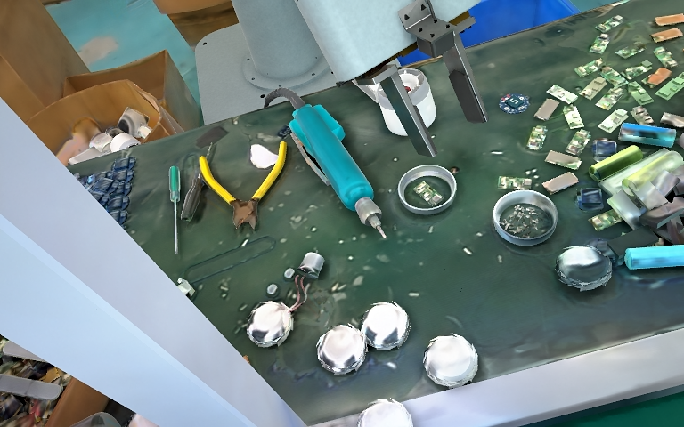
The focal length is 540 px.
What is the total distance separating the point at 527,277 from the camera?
48.2cm

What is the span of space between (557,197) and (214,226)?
36.0 cm

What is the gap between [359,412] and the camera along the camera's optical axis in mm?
443

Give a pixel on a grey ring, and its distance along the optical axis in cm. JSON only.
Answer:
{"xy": [428, 169], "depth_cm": 57.1}

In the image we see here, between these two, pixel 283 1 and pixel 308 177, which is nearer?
pixel 308 177

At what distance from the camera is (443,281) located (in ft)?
1.632

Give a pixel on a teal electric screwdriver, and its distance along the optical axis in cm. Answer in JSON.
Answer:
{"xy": [336, 158], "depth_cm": 56.8}

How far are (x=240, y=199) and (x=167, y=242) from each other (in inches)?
3.64

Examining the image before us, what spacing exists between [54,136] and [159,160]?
69.0 centimetres

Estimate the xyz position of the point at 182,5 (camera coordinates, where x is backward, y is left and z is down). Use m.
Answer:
(-1.722, 0.512, -0.666)

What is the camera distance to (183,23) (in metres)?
1.959

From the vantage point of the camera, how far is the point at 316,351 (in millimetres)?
482

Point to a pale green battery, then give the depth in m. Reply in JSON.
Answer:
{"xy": [644, 176], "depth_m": 0.494}

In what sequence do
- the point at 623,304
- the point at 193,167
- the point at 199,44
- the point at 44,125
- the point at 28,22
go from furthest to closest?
the point at 28,22, the point at 199,44, the point at 44,125, the point at 193,167, the point at 623,304

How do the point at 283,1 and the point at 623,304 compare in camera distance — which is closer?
the point at 623,304

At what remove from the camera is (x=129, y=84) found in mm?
1208

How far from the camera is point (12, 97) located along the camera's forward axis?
156.2 centimetres

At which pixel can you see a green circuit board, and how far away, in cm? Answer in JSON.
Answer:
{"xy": [429, 191], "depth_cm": 55.9}

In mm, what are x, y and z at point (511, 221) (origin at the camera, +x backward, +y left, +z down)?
(-521, -164, 7)

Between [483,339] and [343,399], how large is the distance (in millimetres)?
129

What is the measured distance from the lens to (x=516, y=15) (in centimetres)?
163.2
